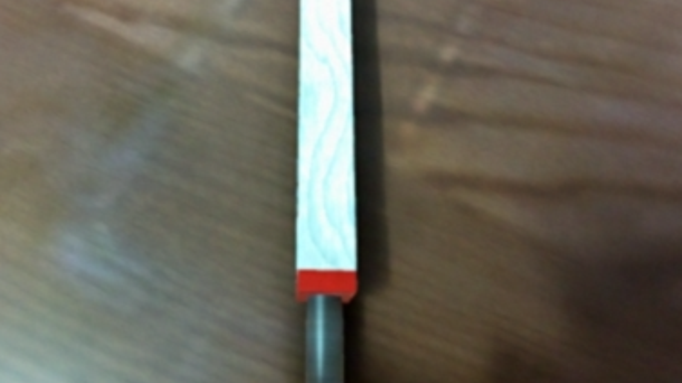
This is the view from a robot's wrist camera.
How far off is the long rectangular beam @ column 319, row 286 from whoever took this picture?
13.8 cm

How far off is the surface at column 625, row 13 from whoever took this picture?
20.4 cm

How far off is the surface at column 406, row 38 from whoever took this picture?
19.2 cm

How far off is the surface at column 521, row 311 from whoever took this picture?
16.1 cm

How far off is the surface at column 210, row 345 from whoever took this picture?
14.9 cm

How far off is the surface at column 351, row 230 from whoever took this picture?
14.4 cm

